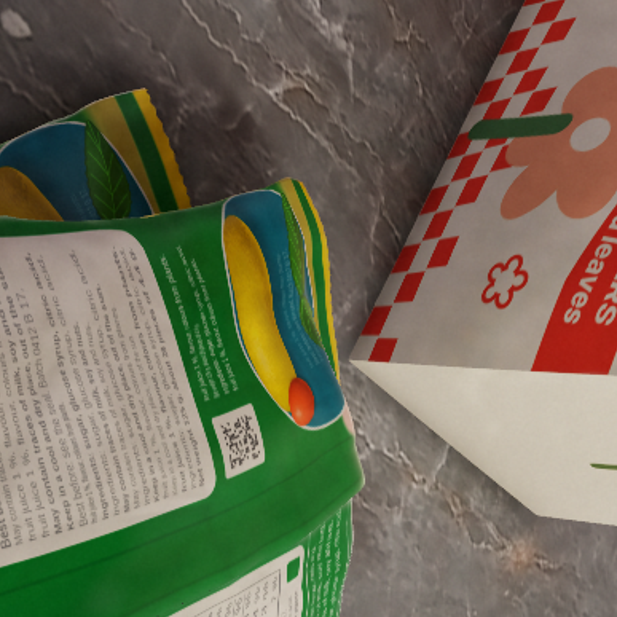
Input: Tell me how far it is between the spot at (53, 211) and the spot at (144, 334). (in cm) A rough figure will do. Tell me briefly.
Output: About 5cm apart.
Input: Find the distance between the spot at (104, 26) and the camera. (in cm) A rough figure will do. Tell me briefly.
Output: It's 27cm away.
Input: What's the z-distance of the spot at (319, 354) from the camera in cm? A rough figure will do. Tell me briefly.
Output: It's about 24cm away.
